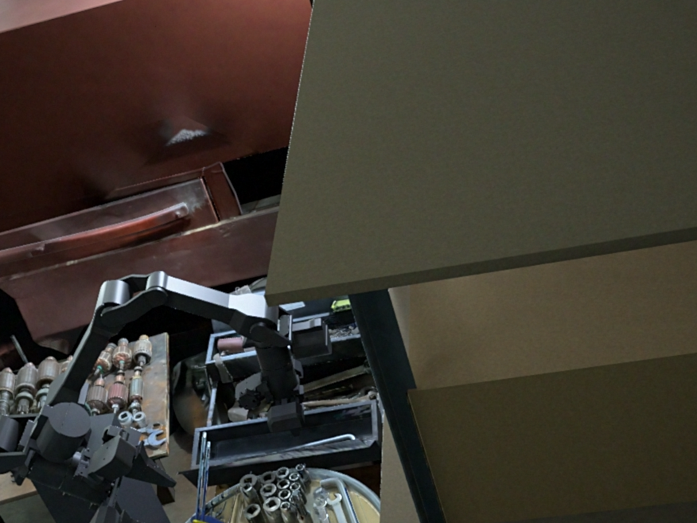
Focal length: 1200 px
In three-dimensional space, how far apart are the spot at pixel (x=531, y=505) and the large starter armature at pixel (x=29, y=387) (m)? Answer in JSON.

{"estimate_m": 1.60}

How far away from the viewer does the spot at pixel (x=539, y=239) sit (m)? Answer in JSON.

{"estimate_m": 1.03}

How do the spot at pixel (x=311, y=385) and the spot at pixel (x=531, y=505) compare, which is closer to the camera? Answer in JSON.

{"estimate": "spot at pixel (x=531, y=505)"}

